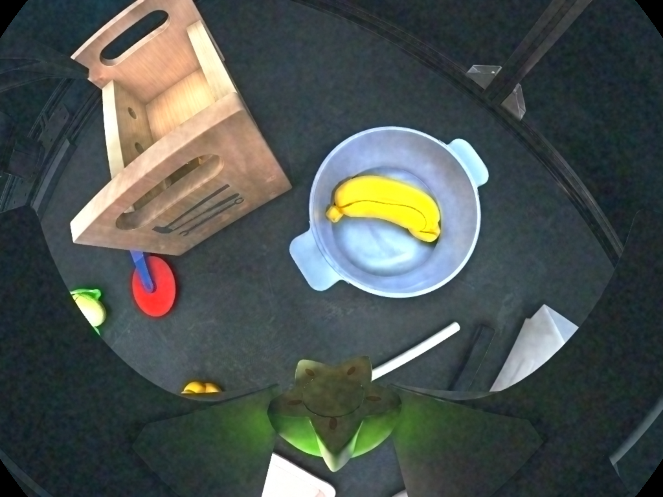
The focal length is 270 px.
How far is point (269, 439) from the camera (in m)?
0.080
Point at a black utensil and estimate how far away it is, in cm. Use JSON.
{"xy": [474, 362], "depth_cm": 20.4}
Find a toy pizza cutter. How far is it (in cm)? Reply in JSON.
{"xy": [156, 281], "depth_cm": 22.2}
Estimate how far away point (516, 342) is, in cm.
20.7
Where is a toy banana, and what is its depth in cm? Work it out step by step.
Location: (384, 193)
Edge pixels: (334, 194), (439, 216)
Size in pixels = sqrt((439 - 334)^2 + (216 - 194)^2) = 107 px
Real size ≈ 8.1 cm
Depth = focal length * real size / size in pixels = 270 * 8.1 / 107 = 20.4 cm
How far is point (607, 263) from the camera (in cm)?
21.4
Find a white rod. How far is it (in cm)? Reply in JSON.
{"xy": [395, 362], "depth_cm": 21.0}
